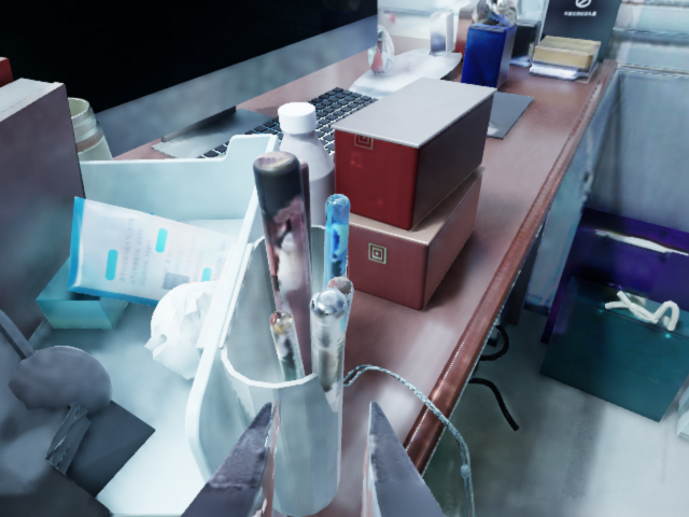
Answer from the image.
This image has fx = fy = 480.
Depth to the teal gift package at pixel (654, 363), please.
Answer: 112.1 centimeters.
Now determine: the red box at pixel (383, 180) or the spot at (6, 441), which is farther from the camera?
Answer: The red box at pixel (383, 180).
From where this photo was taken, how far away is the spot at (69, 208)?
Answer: 27.4 centimeters.
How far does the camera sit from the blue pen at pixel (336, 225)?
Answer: 15.7 centimeters.
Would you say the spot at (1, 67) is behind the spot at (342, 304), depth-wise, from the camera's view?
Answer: Yes.
